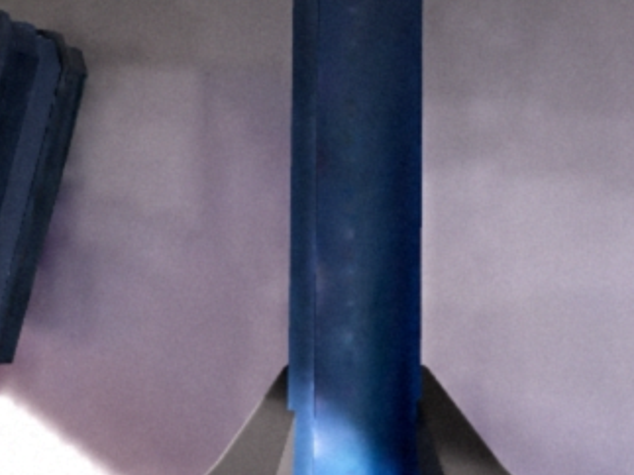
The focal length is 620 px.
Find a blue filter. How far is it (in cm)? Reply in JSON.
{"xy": [48, 189], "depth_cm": 37.0}
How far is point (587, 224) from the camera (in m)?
0.192
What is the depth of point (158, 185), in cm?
31.9
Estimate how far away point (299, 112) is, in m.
0.088
